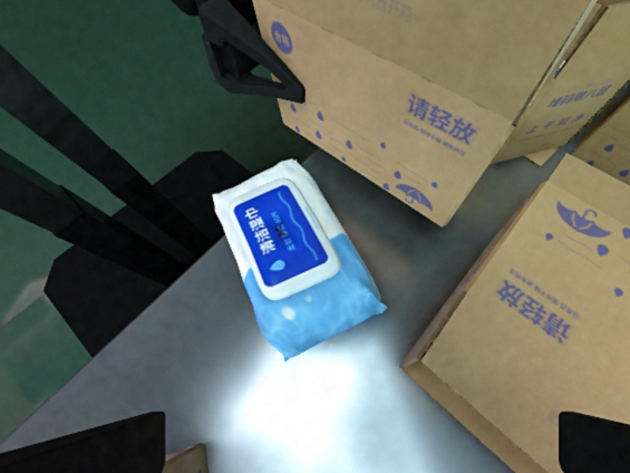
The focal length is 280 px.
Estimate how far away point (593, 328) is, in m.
0.15
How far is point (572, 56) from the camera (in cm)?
19.7
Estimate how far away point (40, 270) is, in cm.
102.6
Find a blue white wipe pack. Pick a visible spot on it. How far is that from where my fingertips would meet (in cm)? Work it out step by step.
Where the fingertips would meet: at (361, 437), depth ≈ 7.2 cm
Blue white wipe pack: at (302, 269), depth ≈ 20.8 cm
Ahead = object depth − fingertip depth = 20.8 − 7.2 = 13.6 cm
Right of the fingertips ≈ -3.2 cm
Down from the fingertips ≈ -2.6 cm
Distance = √(ahead² + right² + down²) = √(13.6² + (-3.2)² + (-2.6)²) = 14.2 cm
